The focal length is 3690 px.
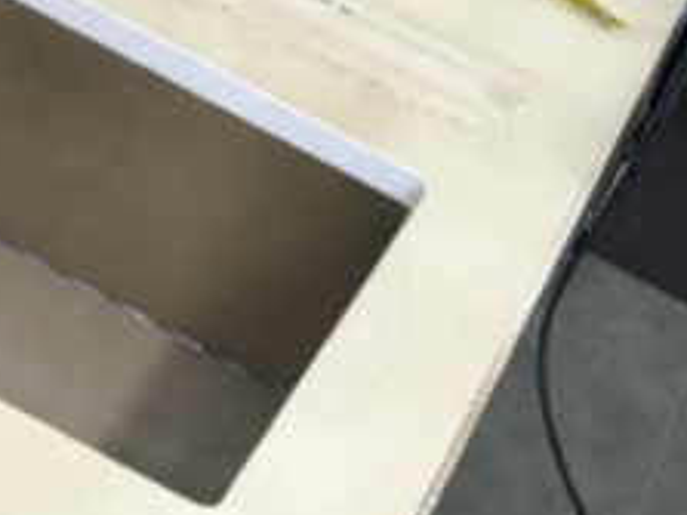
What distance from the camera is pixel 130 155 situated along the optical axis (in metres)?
2.208

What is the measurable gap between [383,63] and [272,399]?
243 mm

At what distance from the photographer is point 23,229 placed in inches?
88.02

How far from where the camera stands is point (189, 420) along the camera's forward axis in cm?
213.5

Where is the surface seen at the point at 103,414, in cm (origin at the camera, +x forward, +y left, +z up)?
(209.0, 13.6, -8.9)

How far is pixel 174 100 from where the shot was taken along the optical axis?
219.3 centimetres

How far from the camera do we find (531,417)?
4330 mm

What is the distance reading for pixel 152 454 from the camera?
2.071m

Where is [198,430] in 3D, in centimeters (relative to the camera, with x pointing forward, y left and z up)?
(212.9, 8.4, -10.0)

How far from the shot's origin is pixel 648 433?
445.5 centimetres

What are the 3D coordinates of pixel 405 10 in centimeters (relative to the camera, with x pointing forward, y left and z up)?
(243.3, -4.1, 16.2)

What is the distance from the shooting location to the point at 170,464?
2070 mm

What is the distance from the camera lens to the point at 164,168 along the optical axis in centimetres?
220.6
